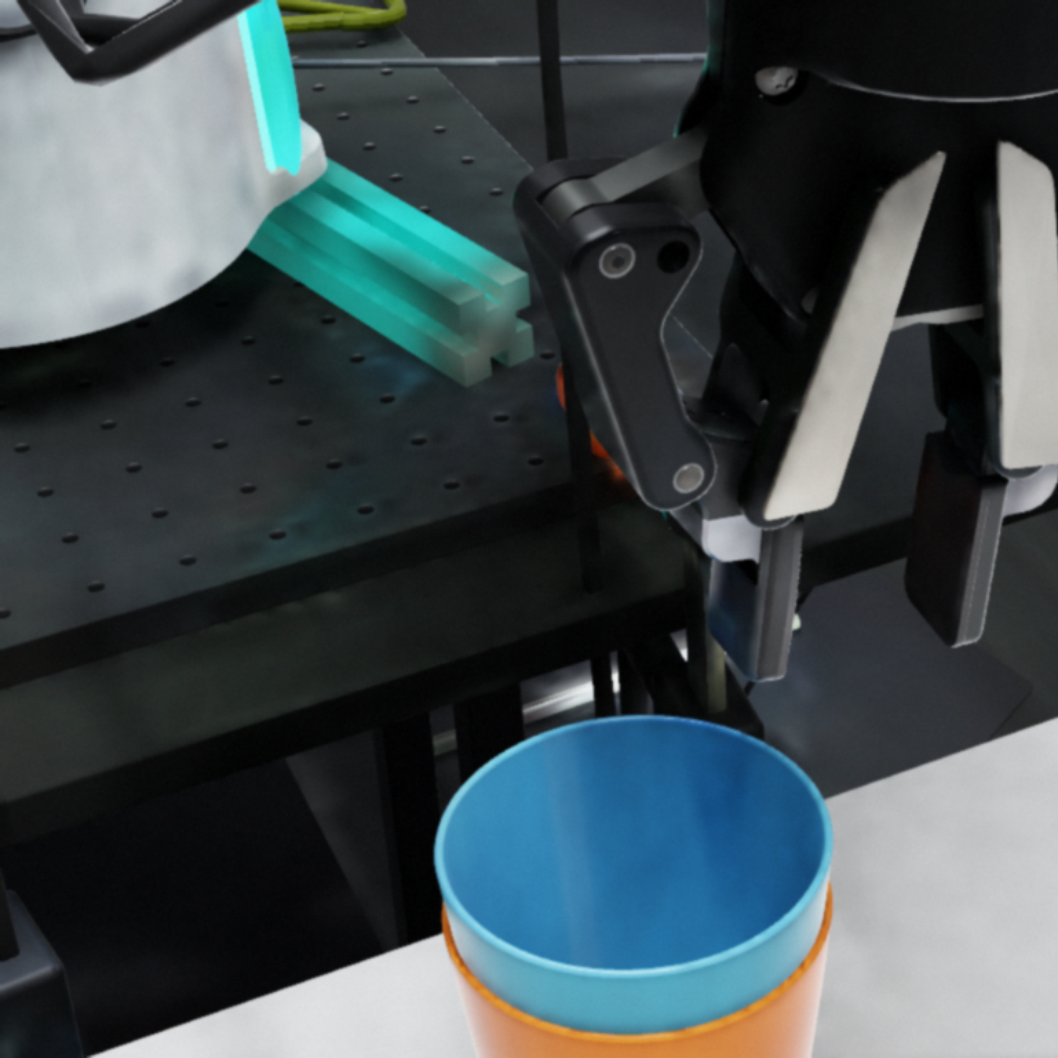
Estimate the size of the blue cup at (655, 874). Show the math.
True span ≈ 7.7 cm
Edge pixels: (437, 874), (828, 874)
Span in the image = 828 − 437 = 391 px
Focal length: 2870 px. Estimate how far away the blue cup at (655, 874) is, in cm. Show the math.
Depth = focal length × true span ÷ span in the image = 2870 × 7.7 ÷ 391 = 56.5 cm
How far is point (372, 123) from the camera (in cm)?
98.2
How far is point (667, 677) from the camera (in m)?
0.790
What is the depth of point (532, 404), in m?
0.831
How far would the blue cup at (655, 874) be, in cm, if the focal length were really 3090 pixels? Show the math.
Depth = focal length × true span ÷ span in the image = 3090 × 7.7 ÷ 391 = 60.9 cm
